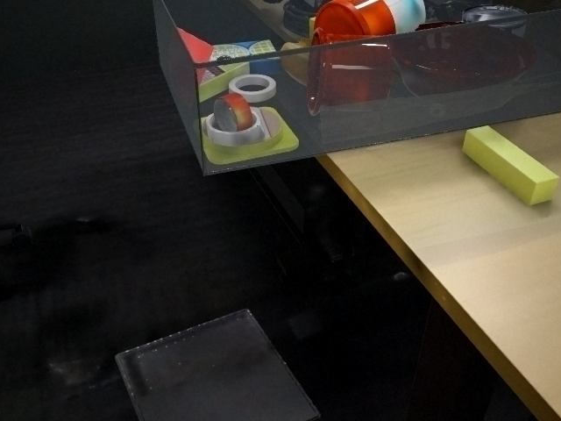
The depth gap between the surface at <373, 215> and the farther surface at <302, 189> is 1.1 m.
The estimated depth of the yellow block at <513, 167> from the camera is 0.5 m.
Between the surface at <96, 165> and the surface at <365, 304>, the more distant from the lens is the surface at <96, 165>.
Relative to the camera, the surface at <227, 321> sits at a depth of 1.3 m.
The 3D distance between the surface at <302, 189> and the yellow block at <513, 167> comes to 1.1 m.
The camera is separated from the surface at <524, 199> by 0.5 m.
